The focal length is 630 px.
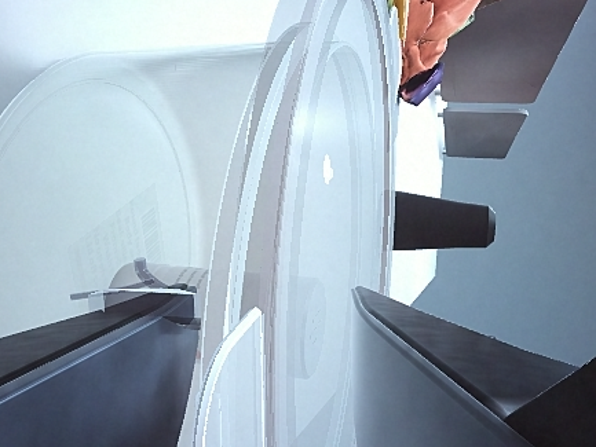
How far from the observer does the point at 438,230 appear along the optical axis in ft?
2.83

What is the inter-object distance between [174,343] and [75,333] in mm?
19

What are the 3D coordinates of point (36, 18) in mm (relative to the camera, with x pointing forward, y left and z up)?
(165, 68, 53)

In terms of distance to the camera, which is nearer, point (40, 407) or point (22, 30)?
point (40, 407)

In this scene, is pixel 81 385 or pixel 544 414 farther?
pixel 81 385

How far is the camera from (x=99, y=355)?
0.06 metres

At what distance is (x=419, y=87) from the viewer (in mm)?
1014

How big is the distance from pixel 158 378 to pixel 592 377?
0.06m

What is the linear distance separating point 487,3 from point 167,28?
3.359 feet

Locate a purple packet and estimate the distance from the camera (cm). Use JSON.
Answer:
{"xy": [414, 94], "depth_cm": 101.6}

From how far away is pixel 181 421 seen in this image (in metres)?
0.09

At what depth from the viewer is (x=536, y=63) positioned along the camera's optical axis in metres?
1.81

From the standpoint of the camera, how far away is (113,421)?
0.07 m

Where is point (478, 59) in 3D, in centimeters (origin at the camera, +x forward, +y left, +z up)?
(181.1, -52.0, 47.2)

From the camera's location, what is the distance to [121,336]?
0.07 metres

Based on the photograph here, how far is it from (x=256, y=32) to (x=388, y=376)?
295mm

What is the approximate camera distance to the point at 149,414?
74 mm

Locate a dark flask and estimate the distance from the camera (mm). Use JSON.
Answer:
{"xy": [419, 229], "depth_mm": 867}

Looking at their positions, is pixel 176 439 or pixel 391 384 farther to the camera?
pixel 176 439
